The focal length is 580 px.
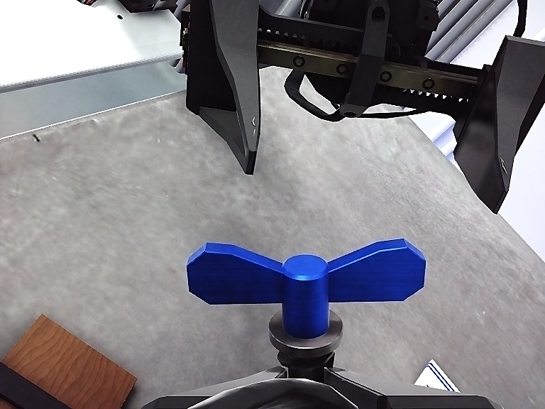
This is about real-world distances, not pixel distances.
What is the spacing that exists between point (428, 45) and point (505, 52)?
1277 millimetres

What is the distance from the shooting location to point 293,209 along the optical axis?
546 mm

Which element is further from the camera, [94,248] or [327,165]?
[327,165]

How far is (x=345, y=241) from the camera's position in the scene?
0.562 metres

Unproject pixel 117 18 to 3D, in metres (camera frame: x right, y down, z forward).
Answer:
(-0.152, -0.182, 0.565)

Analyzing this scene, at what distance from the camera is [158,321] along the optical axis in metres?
0.387

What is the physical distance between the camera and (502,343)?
0.613m

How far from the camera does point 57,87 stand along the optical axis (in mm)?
1563

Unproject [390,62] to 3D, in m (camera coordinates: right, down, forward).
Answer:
(0.054, -0.065, 0.264)

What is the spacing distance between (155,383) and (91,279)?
7.9cm

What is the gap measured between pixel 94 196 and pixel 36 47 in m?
0.150

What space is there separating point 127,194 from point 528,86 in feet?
0.979

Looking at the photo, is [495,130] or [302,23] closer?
[495,130]

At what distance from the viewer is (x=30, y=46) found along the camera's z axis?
47.2 centimetres

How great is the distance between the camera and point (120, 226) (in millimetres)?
417

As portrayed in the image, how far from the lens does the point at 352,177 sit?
0.644 meters

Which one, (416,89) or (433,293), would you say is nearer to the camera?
(416,89)
